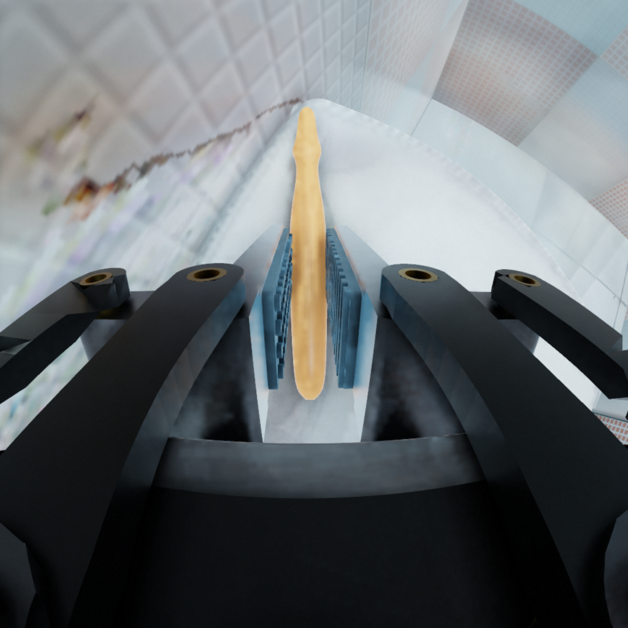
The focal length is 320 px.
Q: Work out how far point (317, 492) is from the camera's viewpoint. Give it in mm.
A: 21 mm
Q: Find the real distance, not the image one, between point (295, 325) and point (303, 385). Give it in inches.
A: 0.8 in
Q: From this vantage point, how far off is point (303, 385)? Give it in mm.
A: 106 mm
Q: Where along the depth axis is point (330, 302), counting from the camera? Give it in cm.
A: 8.8 cm
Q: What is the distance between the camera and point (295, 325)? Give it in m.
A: 0.108 m
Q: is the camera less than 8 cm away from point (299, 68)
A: nope
